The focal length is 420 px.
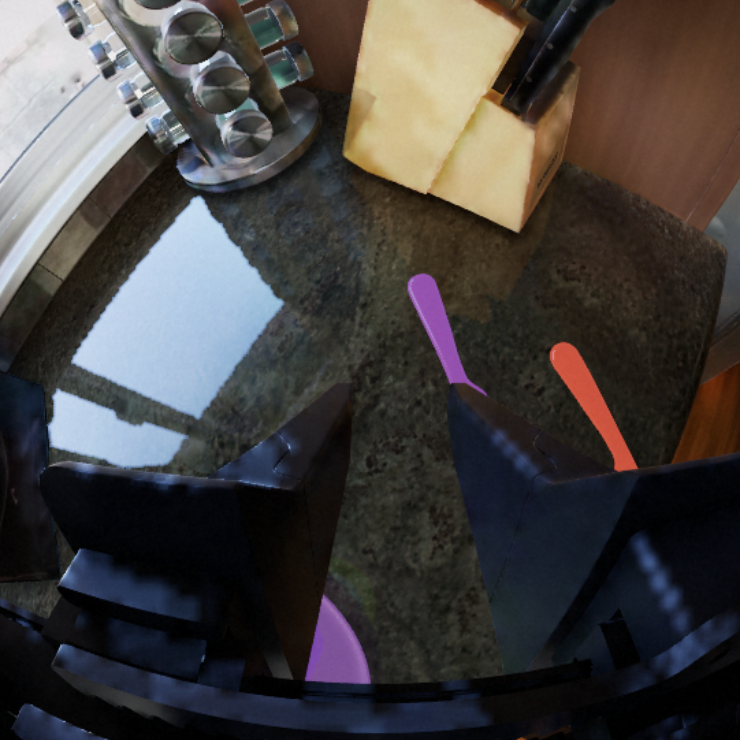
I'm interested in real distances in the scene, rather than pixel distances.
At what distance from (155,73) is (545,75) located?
30.9 centimetres

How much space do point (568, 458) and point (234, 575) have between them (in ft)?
0.181

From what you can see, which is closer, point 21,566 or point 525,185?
point 525,185

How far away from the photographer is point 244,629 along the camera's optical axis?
46 millimetres

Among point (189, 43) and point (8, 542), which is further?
point (8, 542)

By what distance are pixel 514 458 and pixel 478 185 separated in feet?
0.921

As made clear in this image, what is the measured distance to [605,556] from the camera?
0.043m

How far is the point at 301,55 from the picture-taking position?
339mm

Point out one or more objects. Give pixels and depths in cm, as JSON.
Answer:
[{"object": "orange knife", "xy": [562, 360], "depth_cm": 27.5}, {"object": "purple knife", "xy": [431, 312], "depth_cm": 30.5}, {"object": "black-handled knife", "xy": [553, 55], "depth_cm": 15.8}]

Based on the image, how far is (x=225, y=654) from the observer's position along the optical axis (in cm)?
3.9

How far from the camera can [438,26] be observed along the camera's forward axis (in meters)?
0.176

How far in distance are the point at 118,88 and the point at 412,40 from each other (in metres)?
0.295

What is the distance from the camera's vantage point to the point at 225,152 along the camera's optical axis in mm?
372

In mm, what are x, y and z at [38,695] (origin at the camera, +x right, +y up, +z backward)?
(-42, -43, -30)

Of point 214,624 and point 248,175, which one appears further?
point 248,175

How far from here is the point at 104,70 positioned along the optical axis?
25.0 cm

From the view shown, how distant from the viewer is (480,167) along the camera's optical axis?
0.273 meters

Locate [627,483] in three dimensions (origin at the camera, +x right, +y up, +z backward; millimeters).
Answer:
(28, -13, -39)
